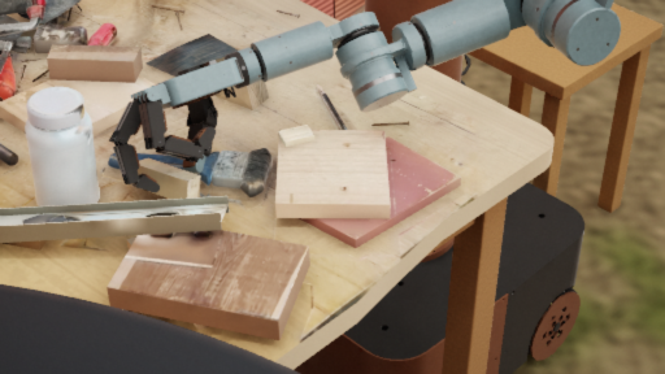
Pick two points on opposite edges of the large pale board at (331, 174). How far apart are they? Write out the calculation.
Real size: about 13.2 cm
Endpoints: (276, 174), (388, 174)
Apparent size = 388 - 276 = 112 px
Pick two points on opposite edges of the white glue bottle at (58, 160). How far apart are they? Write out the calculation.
Real size: about 7.2 cm
Endpoints: (31, 164), (94, 157)
Apparent size = sqrt((94 - 31)^2 + (164 - 157)^2) = 63 px
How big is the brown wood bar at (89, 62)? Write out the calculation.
Real size: about 12.3 cm
Endpoints: (48, 61), (142, 65)
Apparent size = sqrt((142 - 48)^2 + (65 - 61)^2) = 94 px
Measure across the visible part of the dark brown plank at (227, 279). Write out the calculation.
Real size: about 19.5 cm
Endpoints: (123, 259), (298, 294)
Apparent size = sqrt((298 - 123)^2 + (294 - 259)^2) = 178 px
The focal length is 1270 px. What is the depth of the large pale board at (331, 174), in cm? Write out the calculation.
Depth = focal length * real size / apparent size = 1270 * 13.2 / 112 = 149.7 cm
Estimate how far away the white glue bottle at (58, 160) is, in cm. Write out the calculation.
Depth = focal length * real size / apparent size = 1270 * 7.2 / 63 = 145.1 cm
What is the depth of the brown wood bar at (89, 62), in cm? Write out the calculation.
Depth = focal length * real size / apparent size = 1270 * 12.3 / 94 = 166.2 cm
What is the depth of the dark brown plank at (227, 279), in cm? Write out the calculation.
Depth = focal length * real size / apparent size = 1270 * 19.5 / 178 = 139.1 cm
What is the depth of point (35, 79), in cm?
172.5
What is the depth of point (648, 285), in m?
2.527
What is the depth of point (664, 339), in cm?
240.6
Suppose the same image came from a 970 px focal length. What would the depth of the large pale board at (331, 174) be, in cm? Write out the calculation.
Depth = focal length * real size / apparent size = 970 * 13.2 / 112 = 114.3 cm
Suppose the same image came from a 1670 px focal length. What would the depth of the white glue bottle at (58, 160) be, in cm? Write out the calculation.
Depth = focal length * real size / apparent size = 1670 * 7.2 / 63 = 190.9 cm
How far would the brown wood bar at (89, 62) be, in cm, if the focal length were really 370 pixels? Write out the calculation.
Depth = focal length * real size / apparent size = 370 * 12.3 / 94 = 48.4 cm
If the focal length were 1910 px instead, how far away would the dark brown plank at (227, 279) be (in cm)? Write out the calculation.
Depth = focal length * real size / apparent size = 1910 * 19.5 / 178 = 209.2 cm
